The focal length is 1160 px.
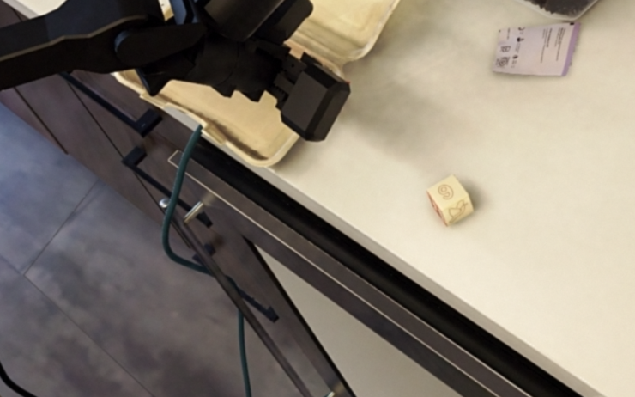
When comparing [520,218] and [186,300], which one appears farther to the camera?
[186,300]

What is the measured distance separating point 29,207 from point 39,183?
6.2 cm

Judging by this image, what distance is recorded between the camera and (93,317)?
228.3 cm

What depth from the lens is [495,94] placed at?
1.18 meters

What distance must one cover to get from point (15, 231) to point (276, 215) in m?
1.36

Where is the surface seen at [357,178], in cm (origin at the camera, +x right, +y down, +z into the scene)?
(4.0, -2.0, 117.4)

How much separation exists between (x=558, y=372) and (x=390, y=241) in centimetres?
20.4

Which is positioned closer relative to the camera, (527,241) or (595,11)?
(527,241)

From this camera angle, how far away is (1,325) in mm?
2342

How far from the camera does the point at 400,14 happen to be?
4.203ft

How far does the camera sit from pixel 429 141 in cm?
117.2

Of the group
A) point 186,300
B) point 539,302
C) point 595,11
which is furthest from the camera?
point 186,300

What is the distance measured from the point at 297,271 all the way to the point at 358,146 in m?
0.18

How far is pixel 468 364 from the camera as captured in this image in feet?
3.55

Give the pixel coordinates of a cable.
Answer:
(195, 138)

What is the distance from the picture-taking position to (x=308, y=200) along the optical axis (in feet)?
3.91

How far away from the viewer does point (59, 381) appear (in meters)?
2.22

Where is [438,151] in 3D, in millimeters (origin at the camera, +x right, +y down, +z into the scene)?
(121, -47, 1161)
